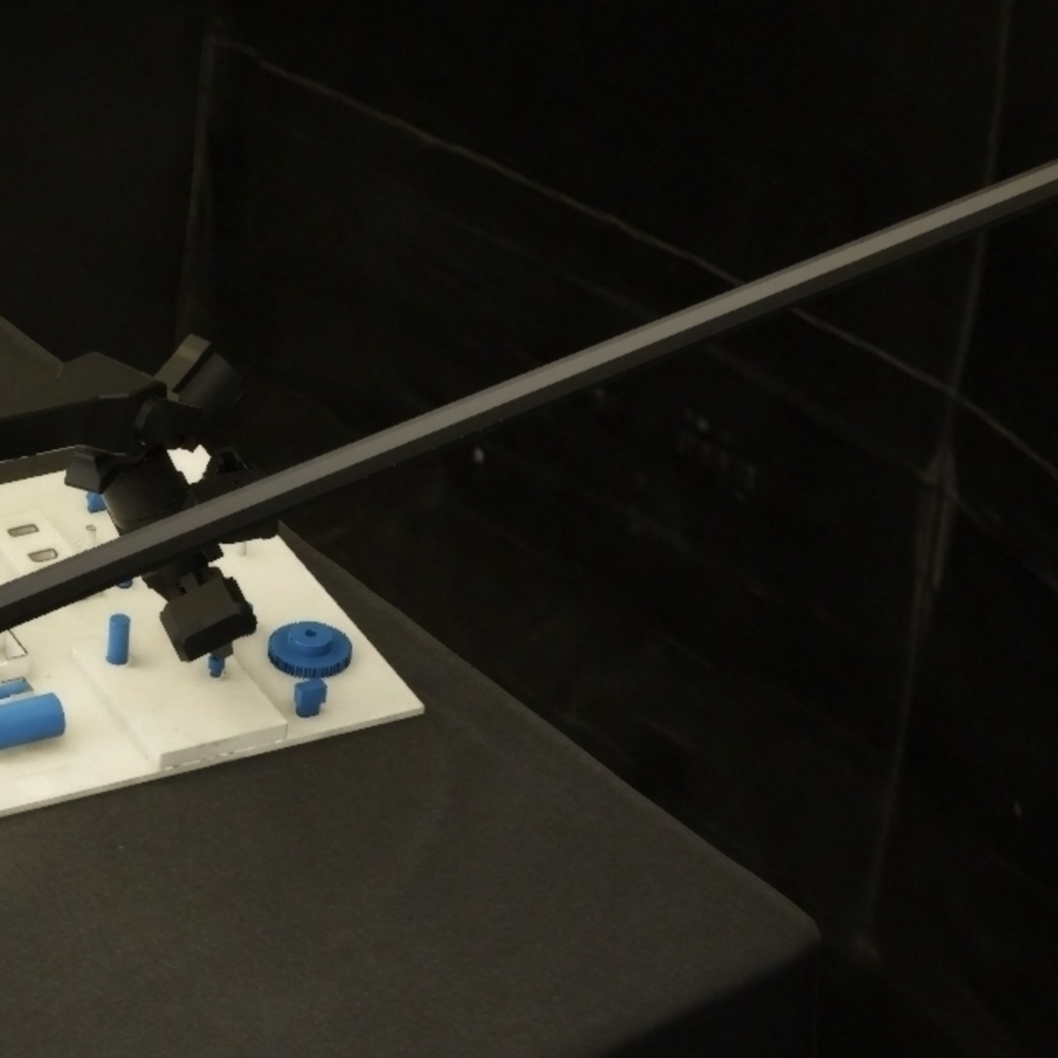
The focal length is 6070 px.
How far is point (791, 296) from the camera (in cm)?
297.0
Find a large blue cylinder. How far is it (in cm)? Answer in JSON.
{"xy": [35, 716], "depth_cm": 438.8}
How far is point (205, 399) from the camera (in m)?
4.348
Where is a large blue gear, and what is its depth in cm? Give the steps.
Position in the image: (333, 653)
Edge pixels: (267, 650), (352, 650)
Apparent span = 352 - 267 = 85 px
True span ~ 6.3 cm
Depth = focal length * true span / apparent span = 6070 * 6.3 / 85 = 449.9 cm
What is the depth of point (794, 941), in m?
4.272
